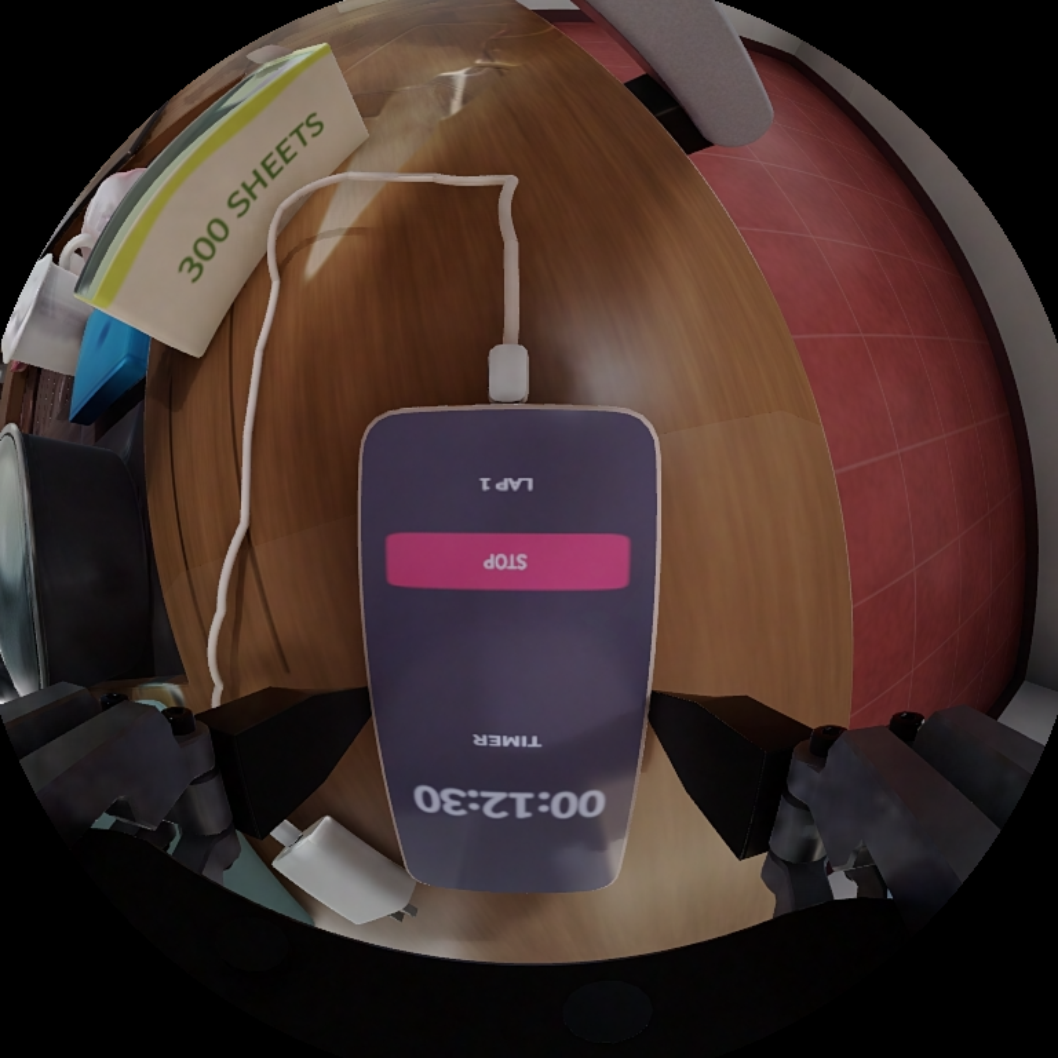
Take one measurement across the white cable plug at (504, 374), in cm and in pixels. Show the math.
Actual size ≈ 1.0 cm
Endpoints: (487, 374), (528, 374)
Size in pixels = 528 − 487 = 41 px
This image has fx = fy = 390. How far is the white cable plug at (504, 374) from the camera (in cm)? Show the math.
Distance = focal length × actual size ÷ size in pixels = 390 × 1.0 ÷ 41 = 9.5 cm
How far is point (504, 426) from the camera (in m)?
0.09
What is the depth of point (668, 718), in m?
0.08
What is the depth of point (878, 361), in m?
0.82
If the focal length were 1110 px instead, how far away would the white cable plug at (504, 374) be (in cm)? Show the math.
Distance = focal length × actual size ÷ size in pixels = 1110 × 1.0 ÷ 41 = 27.1 cm
